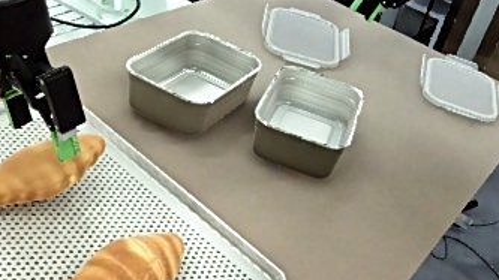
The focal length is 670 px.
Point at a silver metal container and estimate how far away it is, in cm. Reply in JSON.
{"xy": [183, 86], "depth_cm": 97.1}
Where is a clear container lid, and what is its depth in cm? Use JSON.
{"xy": [297, 29], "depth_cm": 122.2}
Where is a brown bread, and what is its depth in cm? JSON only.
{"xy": [48, 174], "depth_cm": 67.9}
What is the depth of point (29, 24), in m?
0.592
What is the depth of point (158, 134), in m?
0.864
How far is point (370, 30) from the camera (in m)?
1.341
